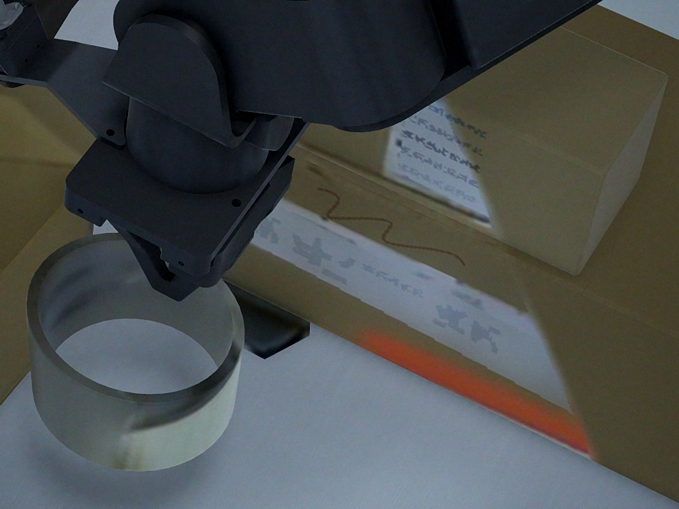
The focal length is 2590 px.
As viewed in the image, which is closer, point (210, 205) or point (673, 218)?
point (210, 205)

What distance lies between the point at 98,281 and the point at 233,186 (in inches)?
4.65

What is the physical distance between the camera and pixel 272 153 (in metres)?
1.02

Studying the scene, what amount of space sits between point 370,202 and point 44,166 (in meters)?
0.16

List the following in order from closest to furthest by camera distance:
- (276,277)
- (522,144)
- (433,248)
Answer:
(522,144) < (433,248) < (276,277)

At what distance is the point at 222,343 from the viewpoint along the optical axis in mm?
1092

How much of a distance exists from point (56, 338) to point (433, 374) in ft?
0.81

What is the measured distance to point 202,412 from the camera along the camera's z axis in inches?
41.40

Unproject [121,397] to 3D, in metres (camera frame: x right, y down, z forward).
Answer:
(-0.087, 0.057, 1.033)

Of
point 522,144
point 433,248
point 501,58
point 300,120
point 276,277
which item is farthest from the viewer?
point 276,277

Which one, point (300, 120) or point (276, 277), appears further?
point (276, 277)

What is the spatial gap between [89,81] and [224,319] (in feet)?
0.40

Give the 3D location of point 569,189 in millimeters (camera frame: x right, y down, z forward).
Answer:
(102, -29, 1144)

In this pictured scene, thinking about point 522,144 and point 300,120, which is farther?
point 522,144

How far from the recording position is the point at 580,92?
115.4cm

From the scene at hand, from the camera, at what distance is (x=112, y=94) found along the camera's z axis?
3.347 feet

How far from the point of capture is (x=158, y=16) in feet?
3.03

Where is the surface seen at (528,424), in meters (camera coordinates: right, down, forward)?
(0.093, 0.084, 1.271)

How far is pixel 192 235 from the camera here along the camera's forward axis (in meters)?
0.99

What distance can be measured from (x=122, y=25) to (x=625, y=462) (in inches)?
16.60

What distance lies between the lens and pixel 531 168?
1146 mm

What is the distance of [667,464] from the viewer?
1238 mm

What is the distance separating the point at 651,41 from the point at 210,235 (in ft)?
1.22
